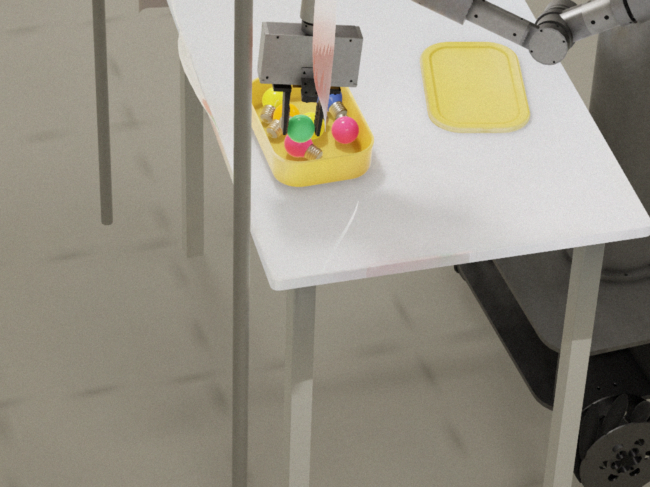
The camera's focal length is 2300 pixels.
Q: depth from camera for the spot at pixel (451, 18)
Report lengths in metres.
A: approximately 3.39 m
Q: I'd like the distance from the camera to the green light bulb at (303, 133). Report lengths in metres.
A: approximately 3.52 m
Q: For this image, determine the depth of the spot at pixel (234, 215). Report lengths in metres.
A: approximately 3.19 m
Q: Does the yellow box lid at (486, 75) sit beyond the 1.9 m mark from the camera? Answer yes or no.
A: yes
